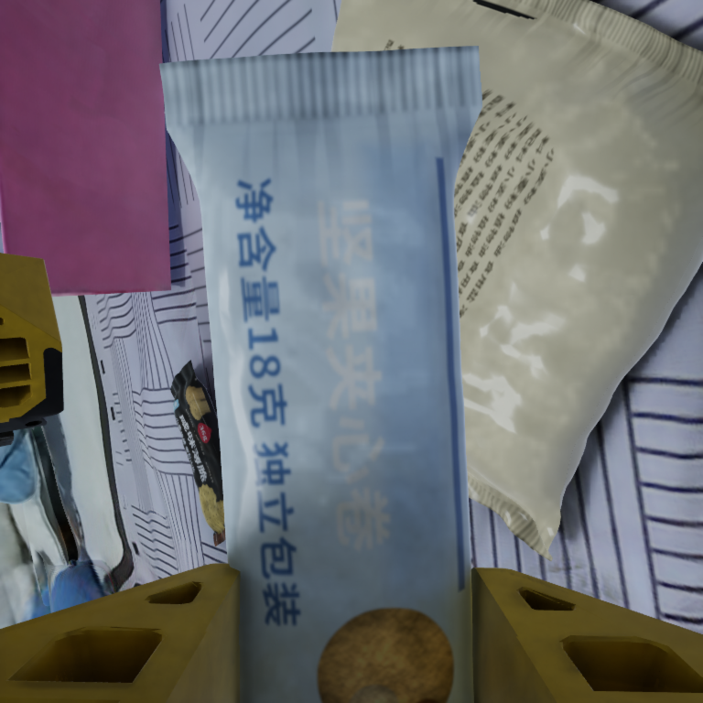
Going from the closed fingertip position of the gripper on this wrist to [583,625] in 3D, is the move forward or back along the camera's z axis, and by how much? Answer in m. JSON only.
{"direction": "back", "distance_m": 0.022}

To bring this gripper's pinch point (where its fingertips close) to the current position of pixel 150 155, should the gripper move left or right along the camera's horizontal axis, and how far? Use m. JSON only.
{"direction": "left", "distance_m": 0.141}

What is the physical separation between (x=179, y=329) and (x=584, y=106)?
1.297 feet

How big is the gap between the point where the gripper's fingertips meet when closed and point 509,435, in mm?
99

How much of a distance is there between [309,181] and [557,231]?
0.094 m

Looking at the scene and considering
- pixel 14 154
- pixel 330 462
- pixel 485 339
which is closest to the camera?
pixel 330 462

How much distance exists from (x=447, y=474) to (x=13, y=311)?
0.550 ft

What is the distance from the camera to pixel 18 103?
0.400 meters

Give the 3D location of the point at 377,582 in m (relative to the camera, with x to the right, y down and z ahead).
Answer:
(0.003, 0.029, 0.082)

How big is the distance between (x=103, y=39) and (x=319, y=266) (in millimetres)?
420

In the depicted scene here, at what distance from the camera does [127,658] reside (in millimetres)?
69

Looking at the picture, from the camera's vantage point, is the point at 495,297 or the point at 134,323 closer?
the point at 495,297

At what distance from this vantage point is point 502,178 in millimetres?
168

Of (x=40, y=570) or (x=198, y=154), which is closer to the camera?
(x=198, y=154)

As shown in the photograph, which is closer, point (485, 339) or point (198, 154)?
point (198, 154)

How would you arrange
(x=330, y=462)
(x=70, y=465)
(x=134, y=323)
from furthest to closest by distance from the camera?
(x=70, y=465), (x=134, y=323), (x=330, y=462)

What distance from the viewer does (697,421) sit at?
0.171 m

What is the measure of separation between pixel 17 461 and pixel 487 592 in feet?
3.599

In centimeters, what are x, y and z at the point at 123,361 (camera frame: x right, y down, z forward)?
(-23.1, 1.0, 65.3)

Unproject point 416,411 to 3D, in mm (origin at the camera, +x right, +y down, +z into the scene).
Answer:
(8, 8, 81)

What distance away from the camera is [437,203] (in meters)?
0.081

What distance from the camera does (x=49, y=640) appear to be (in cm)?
6.5

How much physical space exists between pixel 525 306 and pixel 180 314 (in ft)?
1.213

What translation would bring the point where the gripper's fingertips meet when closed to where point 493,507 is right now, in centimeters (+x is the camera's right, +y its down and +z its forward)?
(4.8, 1.9, 13.0)

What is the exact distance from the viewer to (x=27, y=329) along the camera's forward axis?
0.207 meters

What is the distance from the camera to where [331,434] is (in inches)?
3.16

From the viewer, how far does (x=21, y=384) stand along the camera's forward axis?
0.222m
